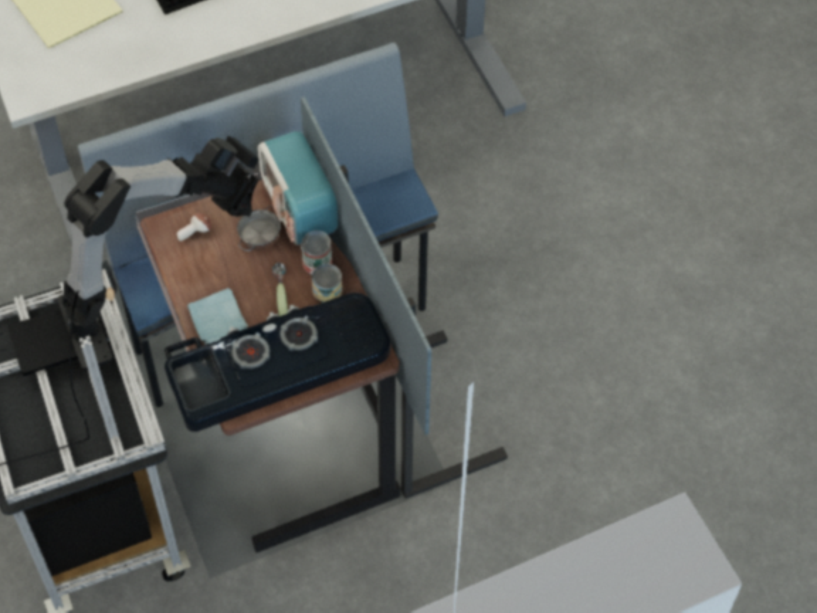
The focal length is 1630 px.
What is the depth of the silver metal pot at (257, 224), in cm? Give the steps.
Actual size ≈ 10.1 cm
Edges: (239, 235), (280, 224)
Apparent size = √((280 − 239)² + (235 − 224)²) = 42 px
Depth = focal length × actual size / apparent size = 1630 × 10.1 / 42 = 392.0 cm
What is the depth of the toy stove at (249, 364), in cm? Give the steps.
Actual size ≈ 47.0 cm
Edges: (173, 392), (379, 317)
Apparent size = √((379 − 173)² + (392 − 317)²) = 219 px
Depth = focal length × actual size / apparent size = 1630 × 47.0 / 219 = 349.8 cm
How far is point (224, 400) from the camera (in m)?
3.409
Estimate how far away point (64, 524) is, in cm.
360.1
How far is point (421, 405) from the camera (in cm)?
345.9
